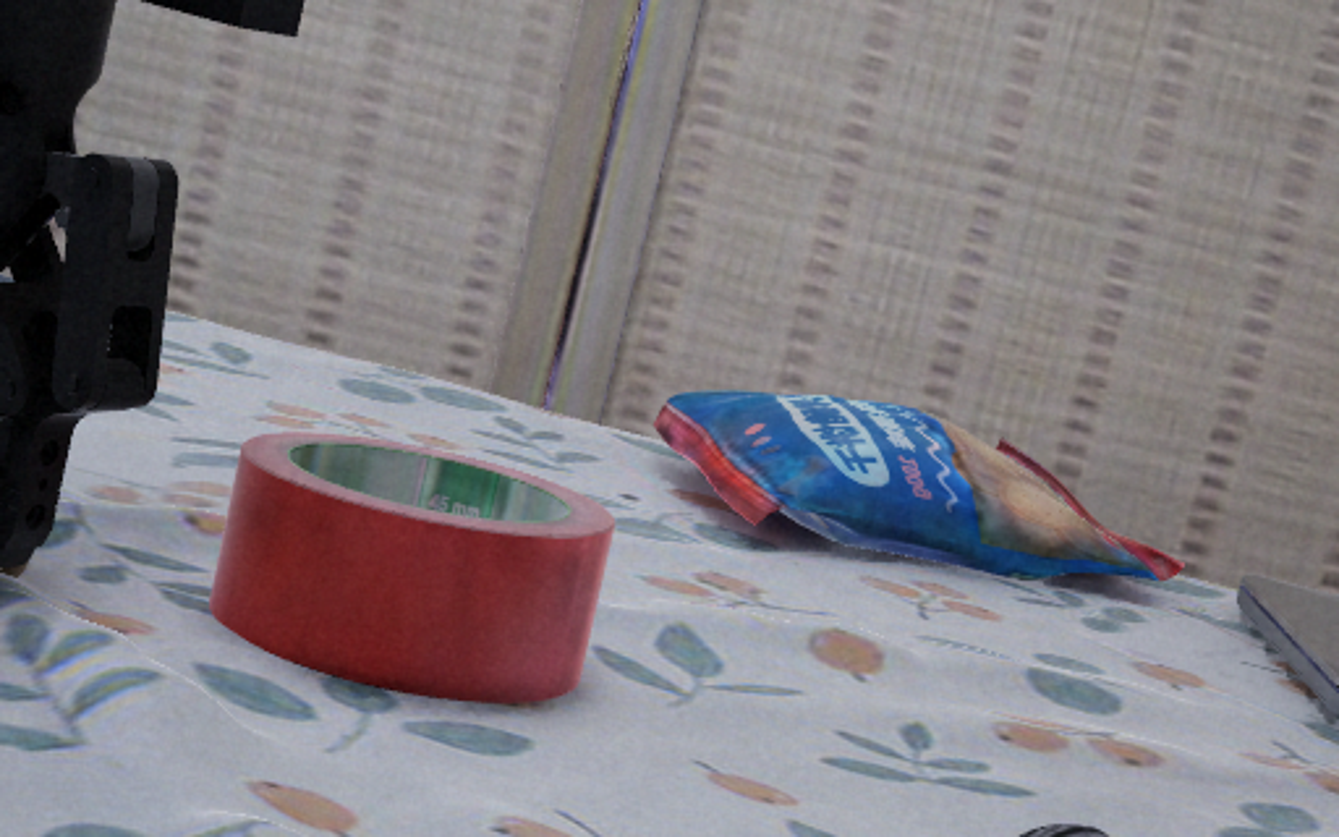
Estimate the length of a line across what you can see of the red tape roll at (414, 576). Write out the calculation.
Real size ≈ 9.7 cm
Edges: (224, 529), (595, 609)
Size in the image = √((595 − 224)² + (609 − 529)²) = 380 px
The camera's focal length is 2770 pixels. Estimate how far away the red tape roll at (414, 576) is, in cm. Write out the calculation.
Distance = focal length × real size / size in the image = 2770 × 9.7 / 380 = 70.7 cm
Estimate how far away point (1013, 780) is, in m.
0.74
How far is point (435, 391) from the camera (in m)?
1.12
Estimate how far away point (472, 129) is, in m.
1.25
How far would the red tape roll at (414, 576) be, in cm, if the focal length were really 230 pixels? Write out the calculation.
Distance = focal length × real size / size in the image = 230 × 9.7 / 380 = 5.9 cm
